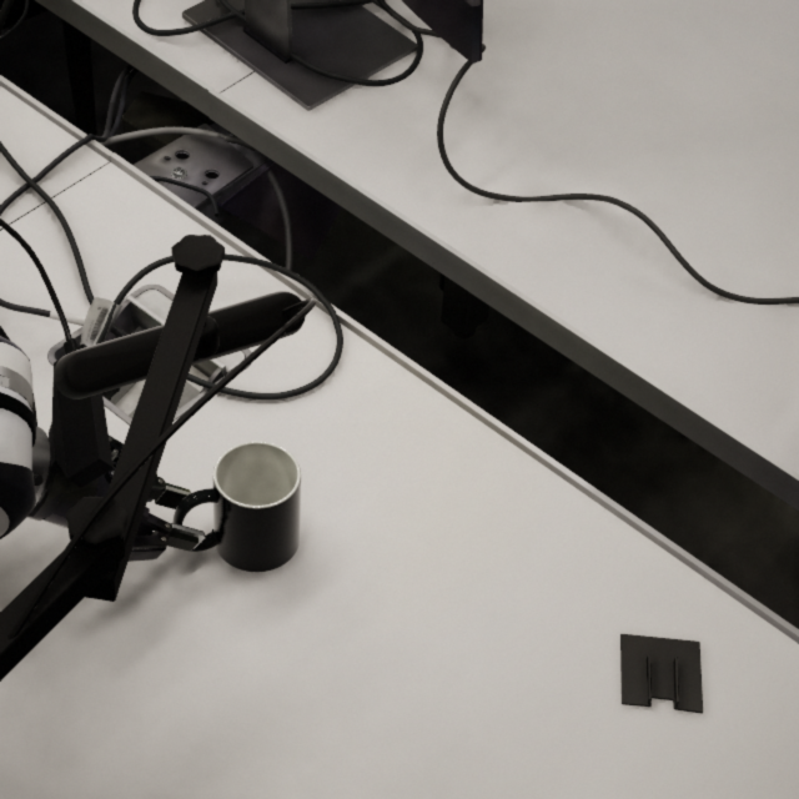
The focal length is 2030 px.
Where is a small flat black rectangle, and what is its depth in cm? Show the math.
Location: (654, 674)
Endpoints: (620, 669), (701, 677)
Size in pixels = √((701 − 620)² + (677 − 669)²) = 81 px
Actual size ≈ 7.4 cm
Distance from the camera = focal length × actual size / size in pixels = 2030 × 7.4 / 81 = 185.5 cm
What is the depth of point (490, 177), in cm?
231.3
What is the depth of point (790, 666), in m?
1.883
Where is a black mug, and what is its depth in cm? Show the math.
Location: (262, 531)
Endpoints: (236, 444), (236, 568)
Size in pixels = 568 − 444 = 124 px
Actual size ≈ 11.8 cm
Distance from the camera = focal length × actual size / size in pixels = 2030 × 11.8 / 124 = 193.2 cm
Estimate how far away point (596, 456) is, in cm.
301.6
